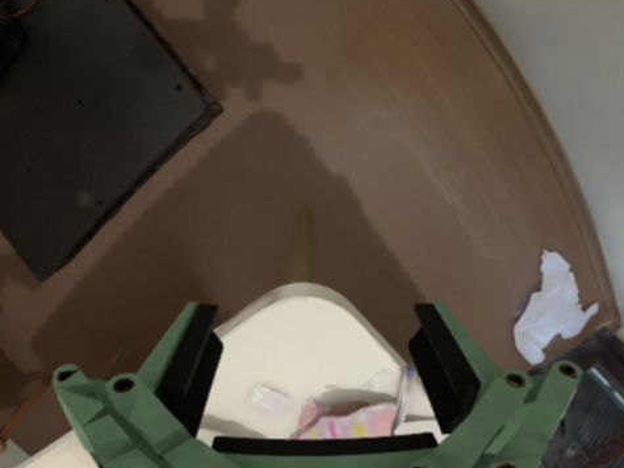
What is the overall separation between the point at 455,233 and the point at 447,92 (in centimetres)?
39.8

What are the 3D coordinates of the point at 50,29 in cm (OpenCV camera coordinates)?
(-47.8, -37.7, 47.5)

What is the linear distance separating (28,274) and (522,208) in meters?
1.669

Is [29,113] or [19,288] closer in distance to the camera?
[29,113]

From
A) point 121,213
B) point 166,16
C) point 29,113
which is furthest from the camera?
point 121,213

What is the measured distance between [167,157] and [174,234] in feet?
1.260

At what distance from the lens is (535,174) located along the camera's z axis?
952 millimetres

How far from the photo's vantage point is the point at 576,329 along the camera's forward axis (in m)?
1.098

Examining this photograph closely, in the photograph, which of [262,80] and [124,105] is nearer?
[124,105]

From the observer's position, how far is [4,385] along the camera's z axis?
1211 millimetres

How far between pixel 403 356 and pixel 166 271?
80.5 cm

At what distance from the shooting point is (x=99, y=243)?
0.994 metres

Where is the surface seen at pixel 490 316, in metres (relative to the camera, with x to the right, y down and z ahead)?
(0.598, 0.273, 1.101)

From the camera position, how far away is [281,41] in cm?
83.5

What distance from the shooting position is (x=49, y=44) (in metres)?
0.484

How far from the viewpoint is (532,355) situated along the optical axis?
3.754 feet

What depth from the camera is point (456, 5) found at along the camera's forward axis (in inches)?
31.57
